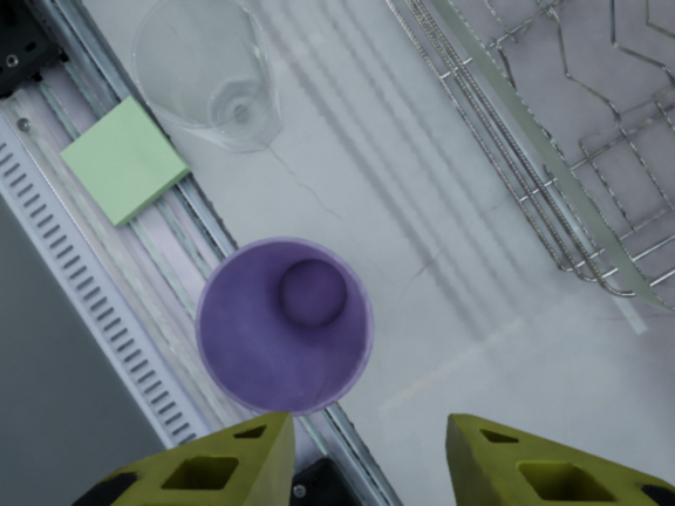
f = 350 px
Straight-line distance, the metal wire dish rack at [445, 7] to the purple cup at [279, 326]: 23 cm.
Along the camera's viewing axis, the purple cup at [279, 326] is 27 cm out.
The camera's distance to the metal wire dish rack at [445, 7] comes out to 18 cm.
In this image, the spot at pixel [97, 115] is behind the clear cup at [227, 46] by roughly 5 cm.
Behind the spot at pixel [536, 183], at a greater camera distance, sits the spot at pixel [670, 302], by 8 cm.
In this image, the spot at pixel [648, 337] is behind the spot at pixel [268, 435] by roughly 21 cm.
The distance from the camera to the spot at pixel [433, 493] is 29 cm.
Seen from the camera, the spot at pixel [408, 46] lies at a depth of 29 cm.
